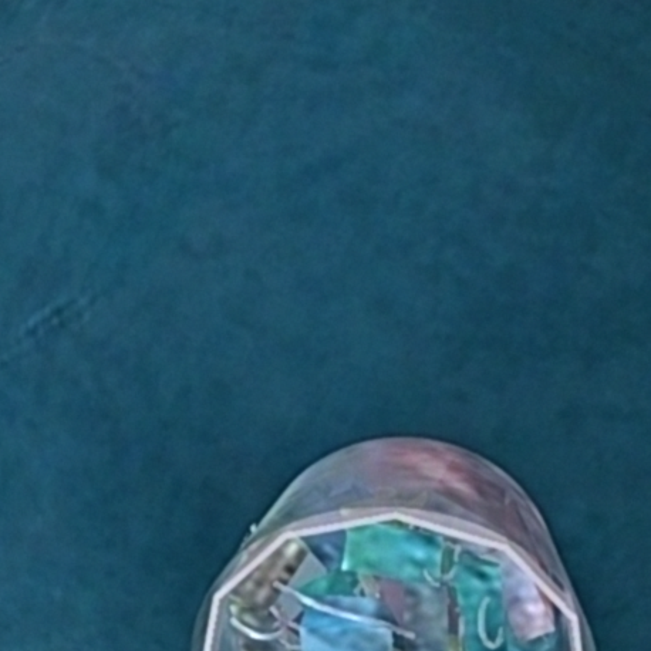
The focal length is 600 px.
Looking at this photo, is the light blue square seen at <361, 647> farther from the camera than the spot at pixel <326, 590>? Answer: No.
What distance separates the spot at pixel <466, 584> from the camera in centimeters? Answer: 13.2cm.
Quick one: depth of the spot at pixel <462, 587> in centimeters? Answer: 13.3cm.
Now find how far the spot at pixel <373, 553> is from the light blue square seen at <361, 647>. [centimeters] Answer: 2.5cm.
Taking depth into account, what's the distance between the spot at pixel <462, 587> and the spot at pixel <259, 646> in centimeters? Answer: 6.1cm.
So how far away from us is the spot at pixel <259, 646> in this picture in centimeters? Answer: 15.0cm.
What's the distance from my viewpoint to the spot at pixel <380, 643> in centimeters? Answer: 13.0cm.
